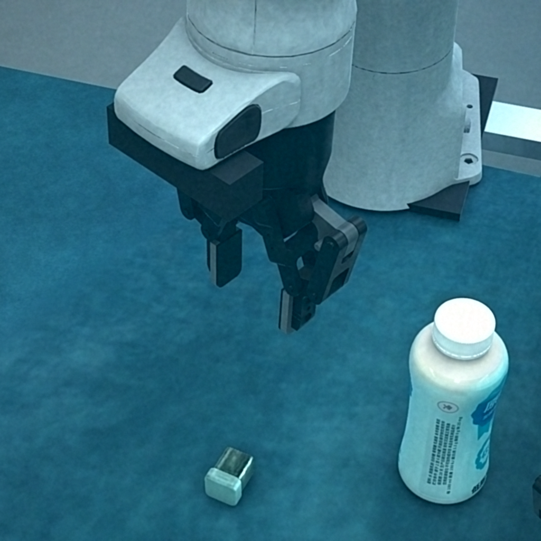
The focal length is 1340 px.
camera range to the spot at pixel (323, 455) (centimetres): 101.2
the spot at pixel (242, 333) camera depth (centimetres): 109.8
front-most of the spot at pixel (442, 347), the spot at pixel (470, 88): spot at pixel (442, 347)
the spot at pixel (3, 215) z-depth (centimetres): 119.6
